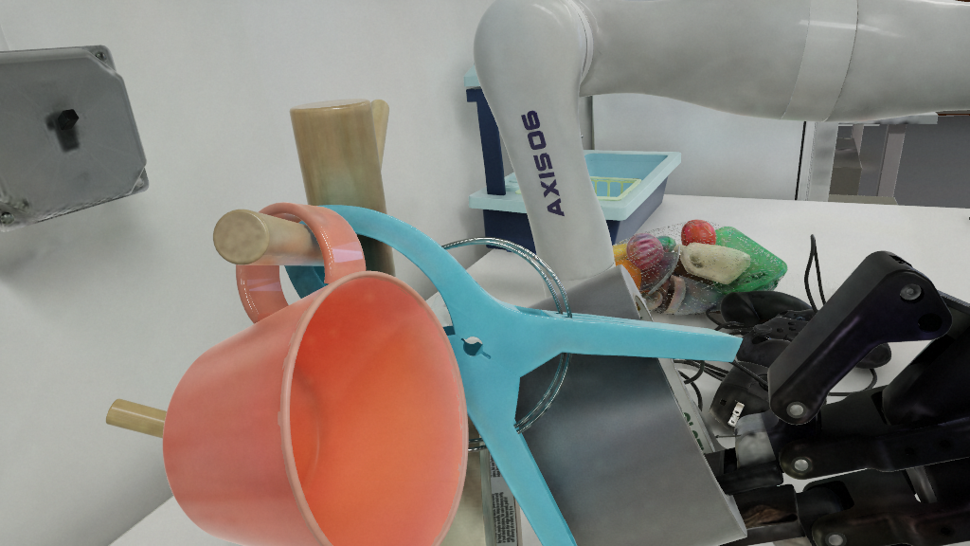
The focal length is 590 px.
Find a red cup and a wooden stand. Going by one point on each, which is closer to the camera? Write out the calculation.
Red cup: at (243, 432), depth ≈ 9.7 cm
Wooden stand: at (343, 156), depth ≈ 16.2 cm
Depths: 9.7 < 16.2
Closer: red cup
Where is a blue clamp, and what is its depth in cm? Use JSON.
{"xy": [511, 334], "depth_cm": 14.8}
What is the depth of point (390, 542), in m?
0.12
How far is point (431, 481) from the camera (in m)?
0.14
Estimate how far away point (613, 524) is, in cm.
17.5
